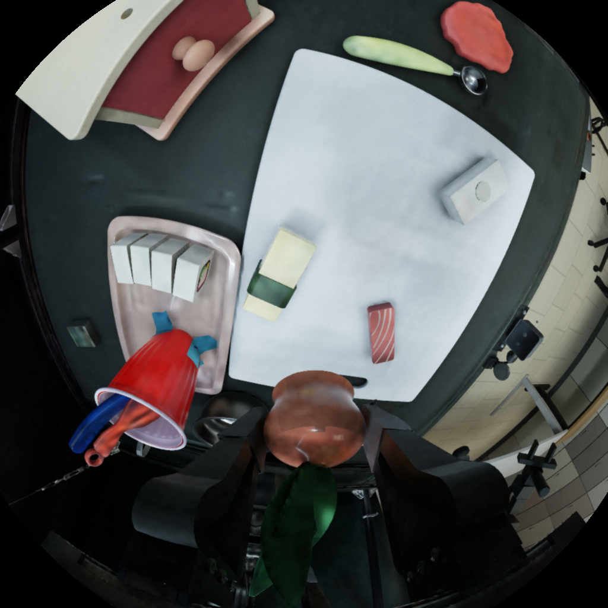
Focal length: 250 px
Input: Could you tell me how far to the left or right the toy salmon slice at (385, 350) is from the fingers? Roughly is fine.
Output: 9cm right.
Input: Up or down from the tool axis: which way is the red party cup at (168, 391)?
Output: Down.
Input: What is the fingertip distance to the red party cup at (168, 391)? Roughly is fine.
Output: Approx. 15cm.
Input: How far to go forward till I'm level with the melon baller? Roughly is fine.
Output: Approx. 5cm.
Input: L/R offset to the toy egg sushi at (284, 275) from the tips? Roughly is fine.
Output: 2cm left.
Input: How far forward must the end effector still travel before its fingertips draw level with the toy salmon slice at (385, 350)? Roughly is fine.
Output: Approx. 15cm.
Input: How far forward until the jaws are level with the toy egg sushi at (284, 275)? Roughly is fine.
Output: Approx. 9cm.
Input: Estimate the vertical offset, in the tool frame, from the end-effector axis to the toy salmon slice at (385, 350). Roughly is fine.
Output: 3cm down.
